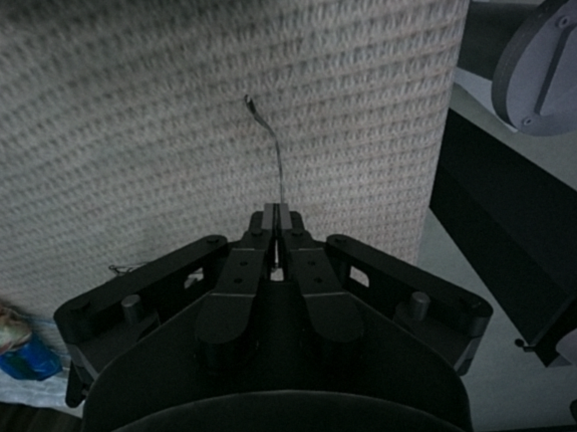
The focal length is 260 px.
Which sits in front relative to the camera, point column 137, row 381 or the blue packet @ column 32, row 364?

point column 137, row 381

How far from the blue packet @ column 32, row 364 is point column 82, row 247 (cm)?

24.3 centimetres

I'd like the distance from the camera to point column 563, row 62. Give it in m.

0.350 metres

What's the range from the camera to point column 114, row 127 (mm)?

169 millimetres

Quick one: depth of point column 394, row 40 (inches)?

5.8 inches

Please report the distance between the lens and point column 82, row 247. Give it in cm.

23.8 centimetres

